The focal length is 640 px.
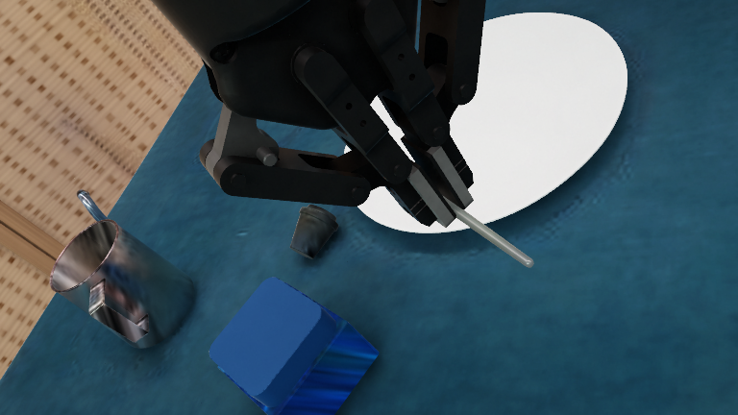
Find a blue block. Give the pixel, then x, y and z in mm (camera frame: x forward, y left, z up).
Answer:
(307, 347), at (346, 33, -76)

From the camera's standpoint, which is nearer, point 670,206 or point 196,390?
point 670,206

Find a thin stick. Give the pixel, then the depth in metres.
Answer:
(499,239), 0.251 metres

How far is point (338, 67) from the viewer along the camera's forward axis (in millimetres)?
204

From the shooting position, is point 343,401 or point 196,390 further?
point 196,390

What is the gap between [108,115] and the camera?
1240mm

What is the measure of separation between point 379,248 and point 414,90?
0.728ft

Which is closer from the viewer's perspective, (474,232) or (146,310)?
(474,232)

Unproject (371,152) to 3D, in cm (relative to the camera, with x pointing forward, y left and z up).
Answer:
(23.4, -0.1, 2.0)

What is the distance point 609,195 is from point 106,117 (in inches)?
43.26

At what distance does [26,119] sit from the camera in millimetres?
1153

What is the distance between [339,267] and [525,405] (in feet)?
0.559

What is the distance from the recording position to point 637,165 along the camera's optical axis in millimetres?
372

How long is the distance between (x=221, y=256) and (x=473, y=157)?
8.72 inches

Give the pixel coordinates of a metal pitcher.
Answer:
(140,281)

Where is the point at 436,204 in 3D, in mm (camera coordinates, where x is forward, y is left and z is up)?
(263, -28, 1)

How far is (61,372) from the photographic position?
20.95 inches

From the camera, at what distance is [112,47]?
1211 mm

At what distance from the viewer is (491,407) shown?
325 mm

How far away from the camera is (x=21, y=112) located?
1.145 m
